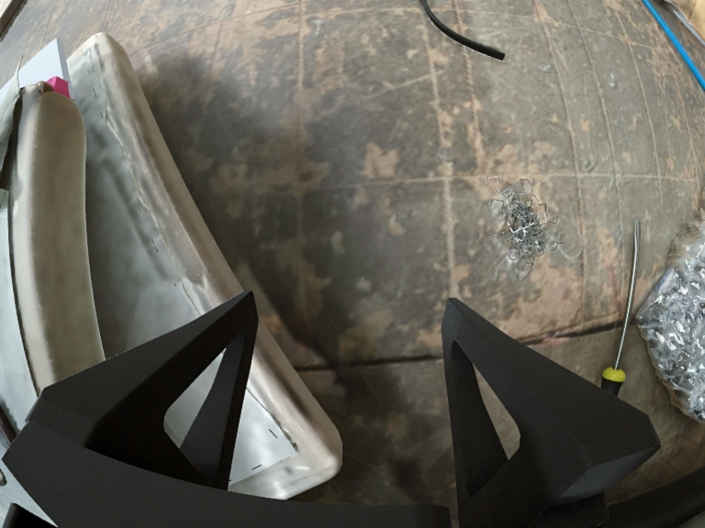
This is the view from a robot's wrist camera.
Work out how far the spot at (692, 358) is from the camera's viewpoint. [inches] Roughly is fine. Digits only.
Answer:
9
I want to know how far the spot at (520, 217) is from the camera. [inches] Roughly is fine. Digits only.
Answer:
10
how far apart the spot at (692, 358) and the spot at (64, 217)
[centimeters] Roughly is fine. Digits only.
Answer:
57
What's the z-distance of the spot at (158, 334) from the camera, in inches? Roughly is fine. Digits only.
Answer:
8
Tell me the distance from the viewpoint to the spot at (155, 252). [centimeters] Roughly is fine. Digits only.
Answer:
20
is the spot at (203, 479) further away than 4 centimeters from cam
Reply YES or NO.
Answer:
YES.
